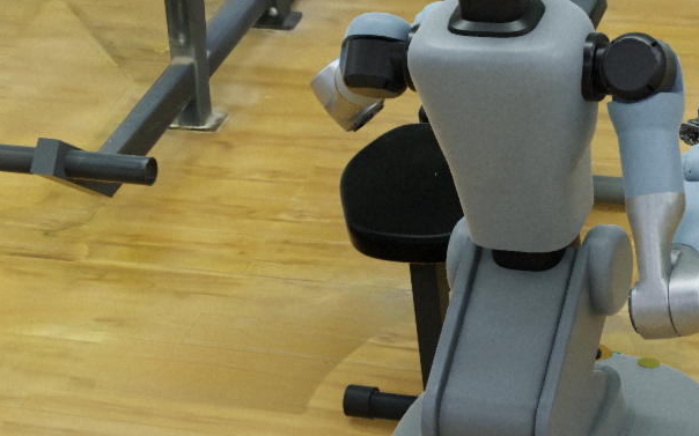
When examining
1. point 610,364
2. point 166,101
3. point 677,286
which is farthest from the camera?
point 166,101

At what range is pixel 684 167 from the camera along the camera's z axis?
4.01 meters

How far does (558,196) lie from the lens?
388.6cm

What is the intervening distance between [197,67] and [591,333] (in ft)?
5.96

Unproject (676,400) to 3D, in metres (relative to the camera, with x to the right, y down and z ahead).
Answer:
(0.529, 0.296, 4.188)

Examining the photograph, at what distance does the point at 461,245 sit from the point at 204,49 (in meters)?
1.69

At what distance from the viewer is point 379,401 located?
4686 millimetres

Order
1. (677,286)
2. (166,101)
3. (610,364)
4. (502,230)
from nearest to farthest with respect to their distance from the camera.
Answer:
(677,286) < (502,230) < (610,364) < (166,101)

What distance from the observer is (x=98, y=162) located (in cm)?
510.1

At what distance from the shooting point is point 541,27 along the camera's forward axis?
12.380ft

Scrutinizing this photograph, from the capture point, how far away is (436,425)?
3940 mm

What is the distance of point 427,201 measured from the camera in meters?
4.47

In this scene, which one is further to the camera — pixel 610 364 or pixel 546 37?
pixel 610 364

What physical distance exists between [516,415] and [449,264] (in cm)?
30.5

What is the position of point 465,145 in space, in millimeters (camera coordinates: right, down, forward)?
(173, -109, 3854)

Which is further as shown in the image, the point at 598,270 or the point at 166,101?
the point at 166,101

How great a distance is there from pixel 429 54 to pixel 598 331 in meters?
0.56

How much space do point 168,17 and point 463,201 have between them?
175.3 cm

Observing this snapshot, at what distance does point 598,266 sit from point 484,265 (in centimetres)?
18.4

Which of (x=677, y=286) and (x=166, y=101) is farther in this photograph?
(x=166, y=101)

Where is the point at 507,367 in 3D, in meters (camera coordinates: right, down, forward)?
(0.240, 0.227, 3.929)

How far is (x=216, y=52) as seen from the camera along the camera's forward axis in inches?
223.88

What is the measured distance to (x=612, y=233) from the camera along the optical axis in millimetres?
4000
